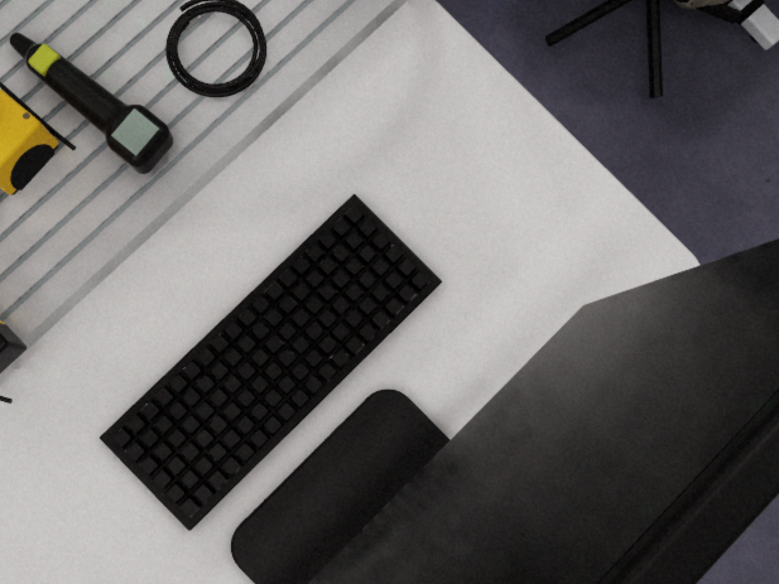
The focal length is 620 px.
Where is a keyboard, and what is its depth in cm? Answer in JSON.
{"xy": [168, 428], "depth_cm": 60.9}
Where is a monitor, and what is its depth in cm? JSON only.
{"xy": [438, 566], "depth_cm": 31.8}
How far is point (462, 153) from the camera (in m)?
0.660
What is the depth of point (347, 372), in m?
0.627
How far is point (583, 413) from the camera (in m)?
0.330
